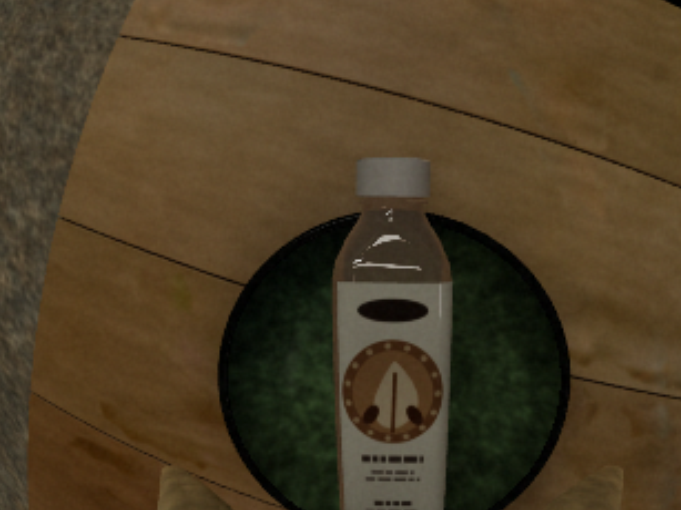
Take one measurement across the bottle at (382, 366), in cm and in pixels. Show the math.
Physical span ≈ 5.5 cm
Edge pixels: (333, 366), (449, 366)
Span in the image = 449 − 333 = 116 px
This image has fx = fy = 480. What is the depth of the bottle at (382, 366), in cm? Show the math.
Depth = focal length × physical span / span in the image = 480 × 5.5 / 116 = 22.8 cm
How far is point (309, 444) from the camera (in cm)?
28.0
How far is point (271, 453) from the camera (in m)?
0.262
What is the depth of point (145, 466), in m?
0.293
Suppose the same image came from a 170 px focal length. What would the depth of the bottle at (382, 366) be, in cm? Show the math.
Depth = focal length × physical span / span in the image = 170 × 5.5 / 116 = 8.1 cm
